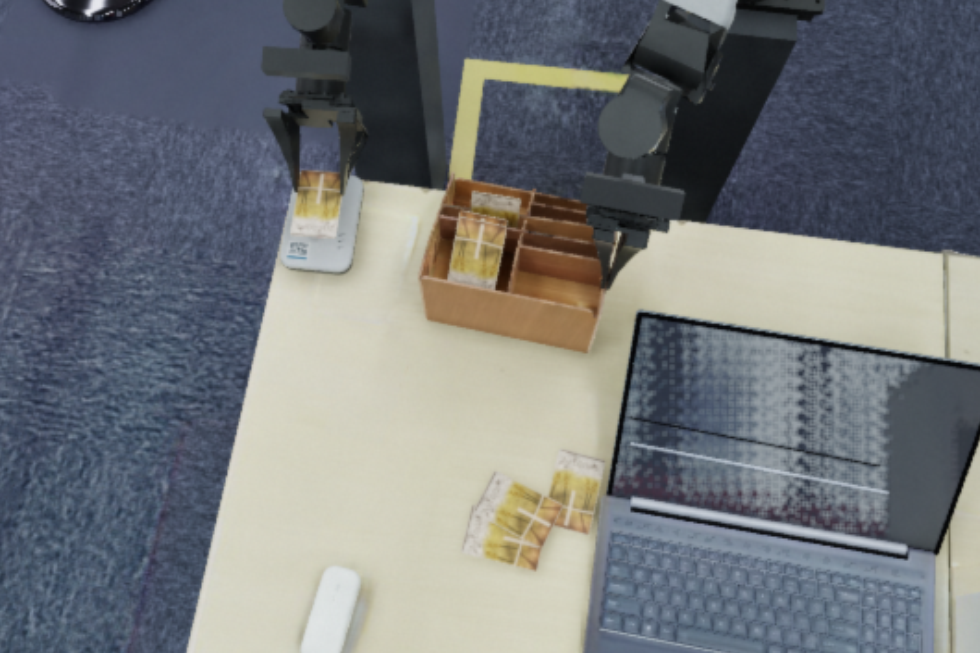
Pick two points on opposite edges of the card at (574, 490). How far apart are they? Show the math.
True span: about 8.4 cm
Endpoints: (564, 529), (583, 455)
Span in pixels = sqrt((583 - 564)^2 + (529 - 455)^2) = 76 px
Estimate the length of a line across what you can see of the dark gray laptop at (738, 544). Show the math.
True span: about 36.1 cm
Endpoints: (597, 520), (935, 578)
Span in pixels = sqrt((935 - 597)^2 + (578 - 520)^2) = 343 px
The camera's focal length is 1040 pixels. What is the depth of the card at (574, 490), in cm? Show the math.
Depth = focal length * true span / span in pixels = 1040 * 8.4 / 76 = 114.9 cm
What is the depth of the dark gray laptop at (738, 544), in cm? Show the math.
Depth = focal length * true span / span in pixels = 1040 * 36.1 / 343 = 109.5 cm
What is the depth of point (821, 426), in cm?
106.9
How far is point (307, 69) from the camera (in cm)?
108.6
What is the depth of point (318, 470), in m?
1.17
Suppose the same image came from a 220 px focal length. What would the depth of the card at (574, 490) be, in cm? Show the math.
Depth = focal length * true span / span in pixels = 220 * 8.4 / 76 = 24.3 cm
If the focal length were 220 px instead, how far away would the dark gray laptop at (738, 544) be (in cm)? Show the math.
Depth = focal length * true span / span in pixels = 220 * 36.1 / 343 = 23.2 cm
